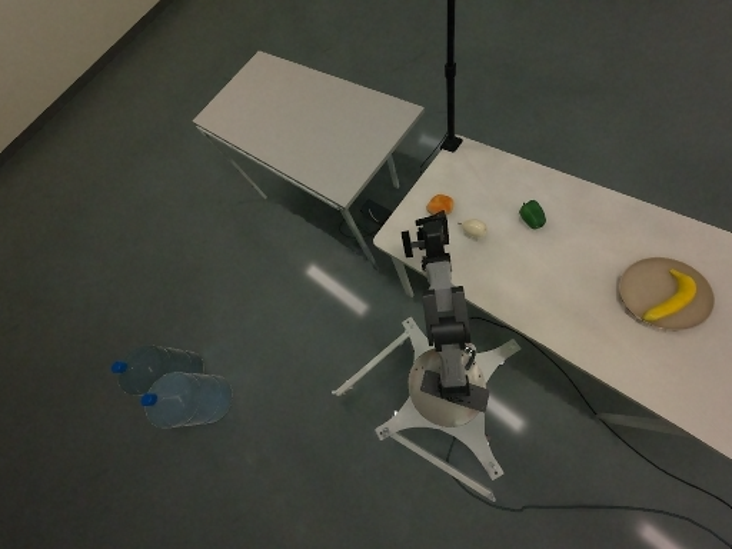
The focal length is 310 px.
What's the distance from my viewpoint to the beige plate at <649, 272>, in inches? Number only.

37.6

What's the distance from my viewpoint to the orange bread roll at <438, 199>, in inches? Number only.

46.5

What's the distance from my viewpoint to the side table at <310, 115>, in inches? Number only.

62.2

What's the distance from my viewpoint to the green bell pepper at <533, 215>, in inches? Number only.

41.4

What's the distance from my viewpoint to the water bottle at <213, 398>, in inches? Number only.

70.3

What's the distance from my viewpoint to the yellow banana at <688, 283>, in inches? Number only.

35.1

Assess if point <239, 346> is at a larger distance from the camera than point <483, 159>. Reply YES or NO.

YES.

